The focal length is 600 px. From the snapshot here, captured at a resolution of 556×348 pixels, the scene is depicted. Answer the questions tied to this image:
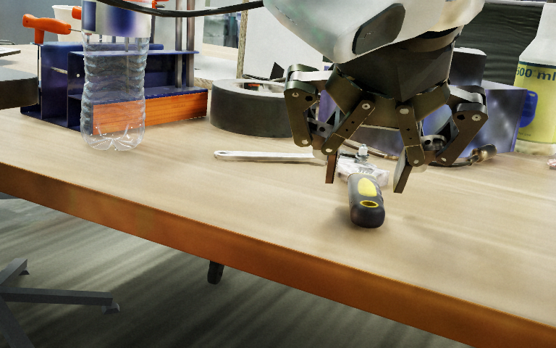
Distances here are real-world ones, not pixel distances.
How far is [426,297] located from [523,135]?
47.2 centimetres

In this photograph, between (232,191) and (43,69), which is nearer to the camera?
(232,191)

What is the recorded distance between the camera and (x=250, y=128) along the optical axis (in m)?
0.696

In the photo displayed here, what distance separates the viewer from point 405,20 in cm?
30.3

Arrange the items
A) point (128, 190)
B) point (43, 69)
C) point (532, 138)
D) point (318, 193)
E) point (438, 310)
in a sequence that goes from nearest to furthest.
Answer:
point (438, 310), point (128, 190), point (318, 193), point (43, 69), point (532, 138)

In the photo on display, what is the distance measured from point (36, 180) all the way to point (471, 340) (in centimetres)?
36.0

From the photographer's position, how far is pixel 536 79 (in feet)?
2.434

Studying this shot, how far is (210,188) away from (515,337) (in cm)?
26.3

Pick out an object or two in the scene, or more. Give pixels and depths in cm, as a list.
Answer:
- silver wrench [270, 156]: 59.8 cm
- clear plastic water bottle [103, 51]: 54.4 cm
- adjustable wrench [373, 209]: 44.3 cm

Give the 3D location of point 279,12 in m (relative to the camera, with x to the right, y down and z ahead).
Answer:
(0.001, -0.084, 0.310)

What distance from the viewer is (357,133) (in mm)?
726

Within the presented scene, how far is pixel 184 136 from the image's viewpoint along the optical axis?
0.666m

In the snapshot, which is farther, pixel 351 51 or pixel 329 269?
pixel 329 269

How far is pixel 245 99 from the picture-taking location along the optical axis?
27.09 inches

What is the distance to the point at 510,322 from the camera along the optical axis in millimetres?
345

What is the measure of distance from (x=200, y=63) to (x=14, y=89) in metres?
0.811

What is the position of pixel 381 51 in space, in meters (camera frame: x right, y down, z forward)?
(0.060, -0.071, 0.345)

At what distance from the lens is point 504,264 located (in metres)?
0.413
